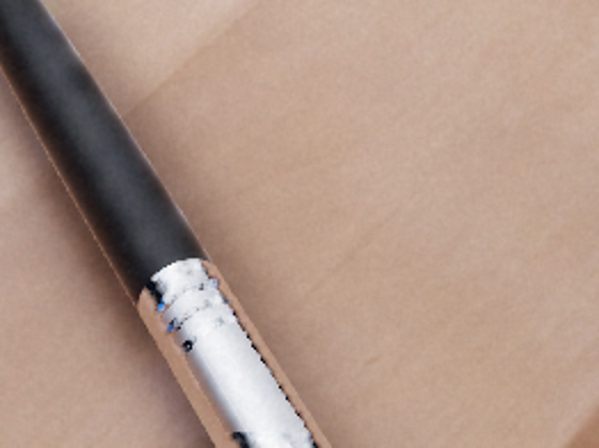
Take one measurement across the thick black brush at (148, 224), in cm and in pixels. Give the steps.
True span ≈ 1.3 cm
Edge pixels: (103, 253), (178, 206)
Apparent span = √((178 − 103)² + (253 − 206)²) = 89 px
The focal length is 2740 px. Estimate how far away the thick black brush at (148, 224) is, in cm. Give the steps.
Depth = focal length × true span / apparent span = 2740 × 1.3 / 89 = 40.0 cm
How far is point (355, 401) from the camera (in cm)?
39.1
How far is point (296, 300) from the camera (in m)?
0.405
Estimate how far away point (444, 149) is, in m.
0.426
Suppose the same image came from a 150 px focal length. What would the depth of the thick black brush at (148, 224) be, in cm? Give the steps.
Depth = focal length × true span / apparent span = 150 × 1.3 / 89 = 2.2 cm
